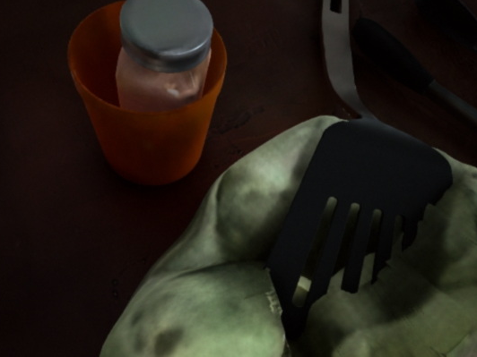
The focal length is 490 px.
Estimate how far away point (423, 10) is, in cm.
42.1
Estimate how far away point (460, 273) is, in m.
0.19
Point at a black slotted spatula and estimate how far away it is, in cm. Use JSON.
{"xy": [390, 154], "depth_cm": 21.5}
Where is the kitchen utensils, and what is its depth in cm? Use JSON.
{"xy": [383, 50], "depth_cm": 36.0}
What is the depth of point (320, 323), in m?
0.19
